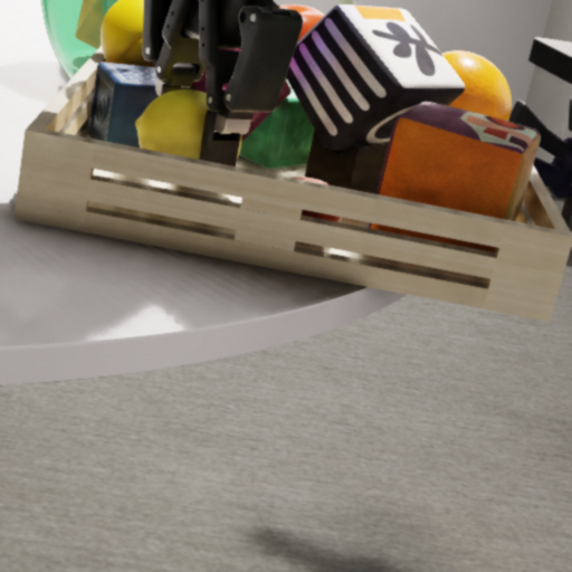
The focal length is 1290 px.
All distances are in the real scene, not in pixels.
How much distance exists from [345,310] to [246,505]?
1255 millimetres

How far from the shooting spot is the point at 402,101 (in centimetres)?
79.2

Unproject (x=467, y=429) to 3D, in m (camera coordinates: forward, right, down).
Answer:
(2.299, 0.323, 0.255)

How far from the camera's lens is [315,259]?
0.708m

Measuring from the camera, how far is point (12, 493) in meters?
1.824

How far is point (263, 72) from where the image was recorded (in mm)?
691

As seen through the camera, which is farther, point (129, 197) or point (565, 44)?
point (565, 44)

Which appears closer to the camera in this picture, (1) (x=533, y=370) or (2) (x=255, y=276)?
(2) (x=255, y=276)

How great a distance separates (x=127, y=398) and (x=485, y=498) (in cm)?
61.0

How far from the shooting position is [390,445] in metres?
2.185

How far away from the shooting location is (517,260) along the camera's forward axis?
70.5 centimetres

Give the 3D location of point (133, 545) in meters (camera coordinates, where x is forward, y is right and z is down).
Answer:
(1.760, -0.207, 0.353)

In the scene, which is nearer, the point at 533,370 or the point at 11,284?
the point at 11,284

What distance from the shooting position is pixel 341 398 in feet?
7.607

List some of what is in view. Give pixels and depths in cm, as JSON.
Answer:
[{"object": "wooden tray", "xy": [198, 202], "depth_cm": 69.8}]

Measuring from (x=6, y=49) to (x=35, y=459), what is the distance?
968 mm

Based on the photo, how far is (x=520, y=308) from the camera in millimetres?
715

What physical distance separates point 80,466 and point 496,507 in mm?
657
